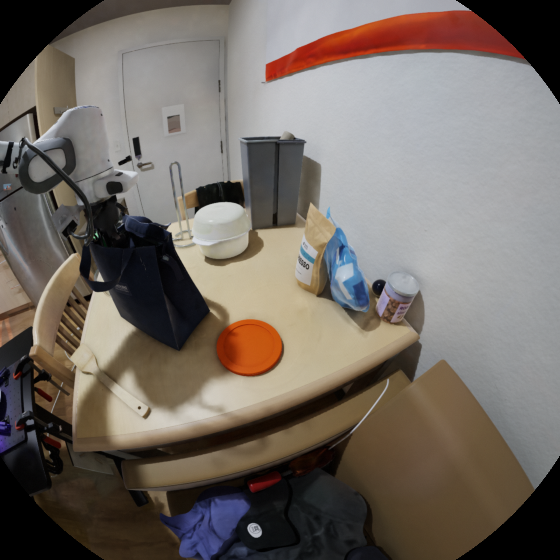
the white round container at (225, 215) camera distance = 67.3 centimetres
the navy blue bag at (155, 272) z distance from camera = 36.7 centimetres
sensor-to-blue plastic bag at (340, 262) distance = 48.3 centimetres
